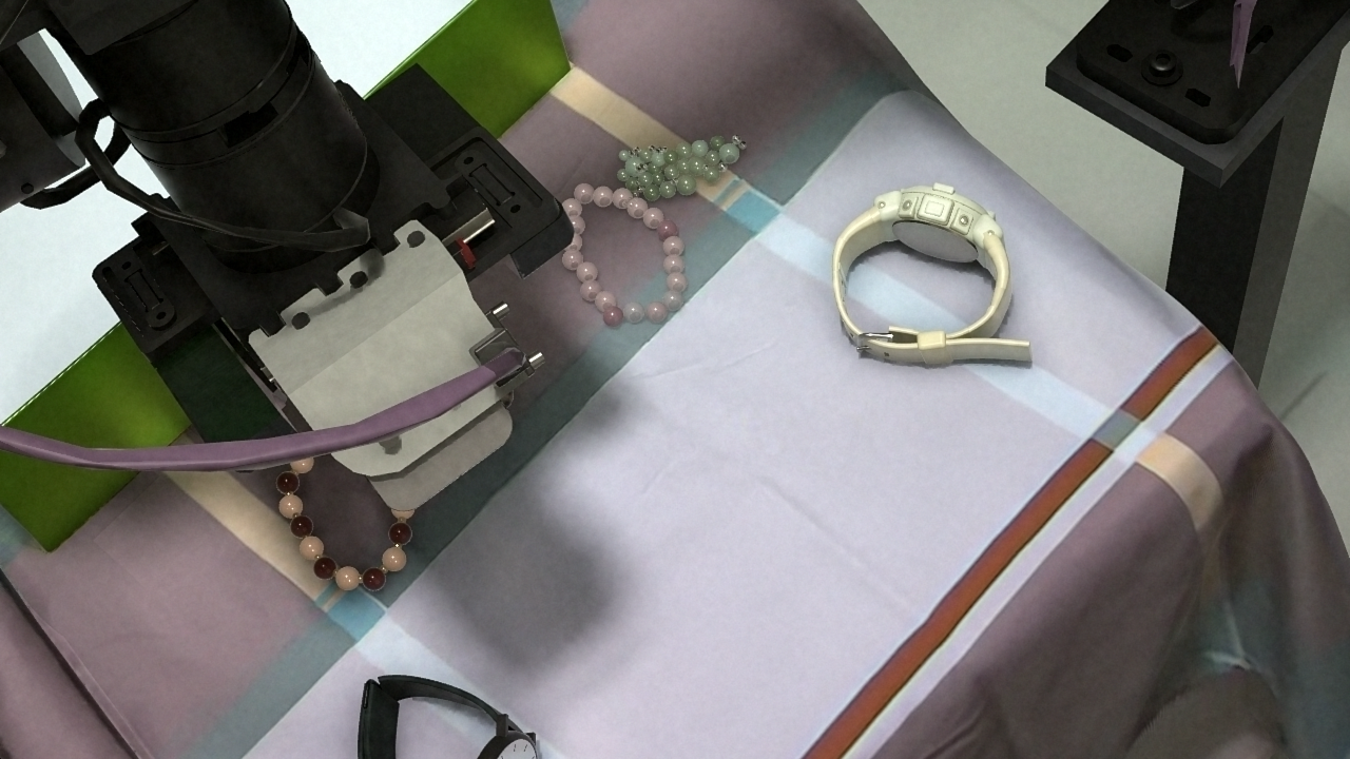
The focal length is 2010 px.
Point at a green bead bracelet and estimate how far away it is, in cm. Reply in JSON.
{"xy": [687, 183], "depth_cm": 76.0}
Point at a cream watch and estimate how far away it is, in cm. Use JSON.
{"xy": [959, 234], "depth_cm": 70.9}
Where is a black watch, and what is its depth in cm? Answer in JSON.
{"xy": [375, 725], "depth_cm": 66.4}
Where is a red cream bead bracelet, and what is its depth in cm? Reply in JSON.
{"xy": [313, 552], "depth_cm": 70.8}
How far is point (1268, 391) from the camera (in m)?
1.181
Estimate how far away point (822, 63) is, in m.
0.788
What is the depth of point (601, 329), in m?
0.744
